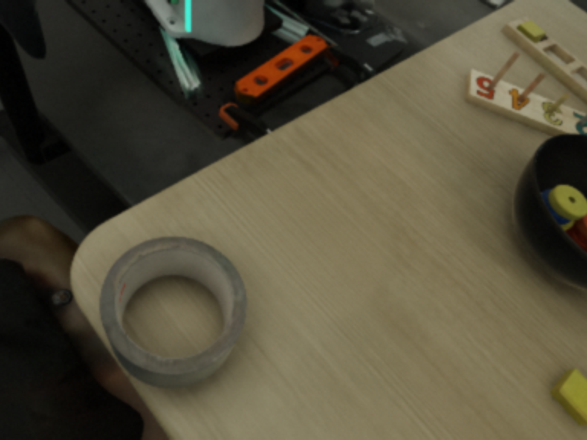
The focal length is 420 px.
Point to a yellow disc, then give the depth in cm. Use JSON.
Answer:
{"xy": [564, 194], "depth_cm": 42.8}

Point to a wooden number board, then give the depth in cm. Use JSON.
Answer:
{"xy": [541, 112], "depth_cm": 55.1}

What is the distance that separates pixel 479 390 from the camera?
34.9 centimetres

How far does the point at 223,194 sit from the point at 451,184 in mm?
247

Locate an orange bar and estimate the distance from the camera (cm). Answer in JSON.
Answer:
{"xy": [245, 90], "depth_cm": 60.0}

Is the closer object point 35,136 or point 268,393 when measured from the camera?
point 268,393

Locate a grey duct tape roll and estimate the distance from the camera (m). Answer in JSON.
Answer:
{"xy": [233, 297], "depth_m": 0.282}

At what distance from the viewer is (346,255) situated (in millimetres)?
381

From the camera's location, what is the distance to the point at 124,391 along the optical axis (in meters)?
0.509

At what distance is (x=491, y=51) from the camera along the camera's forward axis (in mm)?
621

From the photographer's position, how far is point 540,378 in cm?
37.0

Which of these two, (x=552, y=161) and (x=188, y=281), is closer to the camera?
(x=188, y=281)

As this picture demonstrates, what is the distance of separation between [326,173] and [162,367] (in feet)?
0.816

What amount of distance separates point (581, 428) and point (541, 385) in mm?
40

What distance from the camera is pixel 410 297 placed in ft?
1.236

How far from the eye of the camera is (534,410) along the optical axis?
0.353 metres

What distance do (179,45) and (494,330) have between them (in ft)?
1.762

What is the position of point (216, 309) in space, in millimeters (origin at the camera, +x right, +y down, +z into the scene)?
(-61, 70, 325)

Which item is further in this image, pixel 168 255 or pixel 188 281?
pixel 188 281

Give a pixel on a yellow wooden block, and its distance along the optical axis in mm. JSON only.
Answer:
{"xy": [534, 31], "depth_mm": 640}

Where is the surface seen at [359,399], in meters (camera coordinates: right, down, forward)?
(0.049, 0.135, 0.320)

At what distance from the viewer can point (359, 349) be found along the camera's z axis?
0.340 metres

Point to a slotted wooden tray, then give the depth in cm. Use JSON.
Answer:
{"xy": [569, 67], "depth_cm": 62.1}
